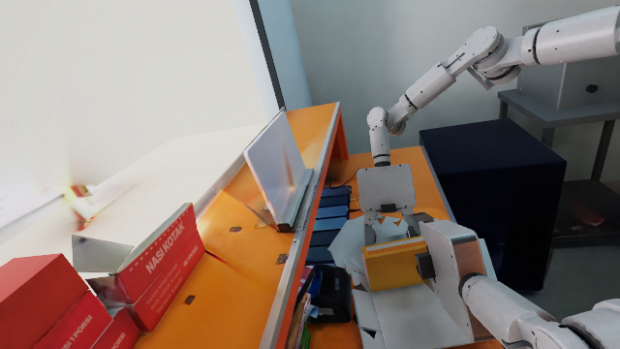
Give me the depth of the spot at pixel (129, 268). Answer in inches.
16 in.
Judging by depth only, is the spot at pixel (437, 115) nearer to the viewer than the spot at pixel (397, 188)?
No.
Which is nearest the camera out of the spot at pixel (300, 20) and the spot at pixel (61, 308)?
The spot at pixel (61, 308).
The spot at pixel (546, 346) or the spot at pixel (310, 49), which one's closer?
The spot at pixel (546, 346).
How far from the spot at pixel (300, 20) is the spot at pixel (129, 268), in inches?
79 in.
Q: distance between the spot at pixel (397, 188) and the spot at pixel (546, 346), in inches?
23 in.
